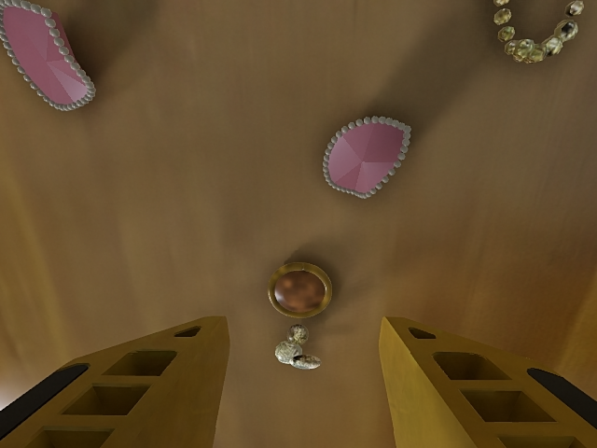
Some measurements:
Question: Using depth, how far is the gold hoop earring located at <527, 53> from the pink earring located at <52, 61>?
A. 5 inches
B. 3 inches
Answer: A

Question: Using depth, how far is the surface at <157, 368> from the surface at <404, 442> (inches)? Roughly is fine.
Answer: 2 inches

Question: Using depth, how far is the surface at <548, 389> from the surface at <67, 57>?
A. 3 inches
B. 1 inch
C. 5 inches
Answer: C

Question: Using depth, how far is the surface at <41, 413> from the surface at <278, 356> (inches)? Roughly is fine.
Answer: 3 inches

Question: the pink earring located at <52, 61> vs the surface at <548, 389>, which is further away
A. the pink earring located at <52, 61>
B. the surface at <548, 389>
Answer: A

